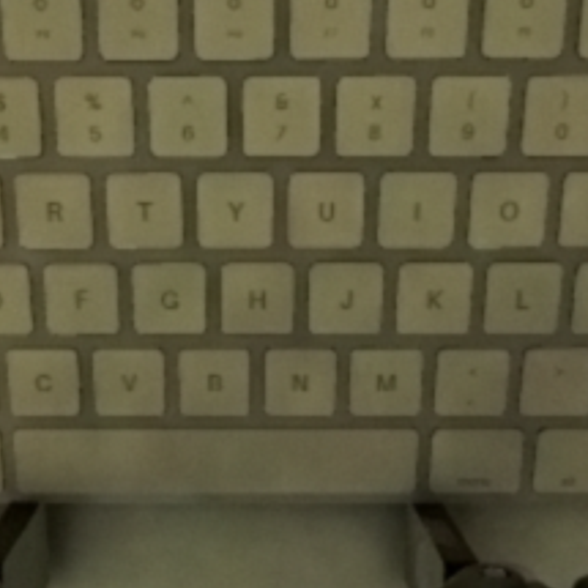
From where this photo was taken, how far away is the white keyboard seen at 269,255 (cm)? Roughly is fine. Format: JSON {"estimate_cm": 17}
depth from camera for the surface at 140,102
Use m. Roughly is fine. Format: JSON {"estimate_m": 0.17}
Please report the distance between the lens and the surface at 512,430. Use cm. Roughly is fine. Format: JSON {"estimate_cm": 18}
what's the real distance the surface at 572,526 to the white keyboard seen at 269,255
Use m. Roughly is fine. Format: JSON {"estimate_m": 0.10}
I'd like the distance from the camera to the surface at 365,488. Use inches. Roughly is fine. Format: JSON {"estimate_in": 7}
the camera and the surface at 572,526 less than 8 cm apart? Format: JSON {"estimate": false}
